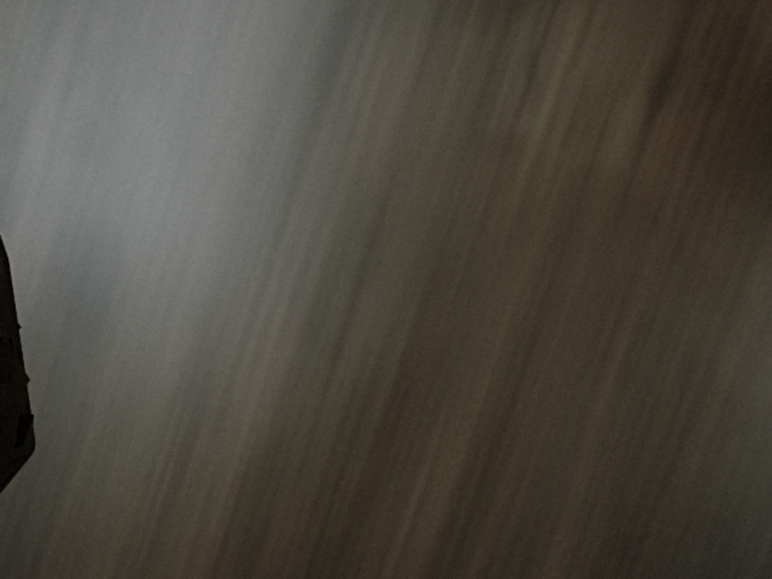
Depth of the spot at pixel (326, 161) from the viewer in cm? 30.1
offset fingertips→the spot at pixel (340, 391), gripper frame, all three axes
[cm] Count right and up and forward as positive. (-2.1, -10.7, 20.1)
How far forward is the spot at pixel (341, 294), measured from the fingertips along where the gripper points in cm? 21.2
Should the TCP slide left or right to align with the spot at pixel (341, 294)? left
Which direction, left or right, aligns the end effector with the spot at pixel (326, 161)? left
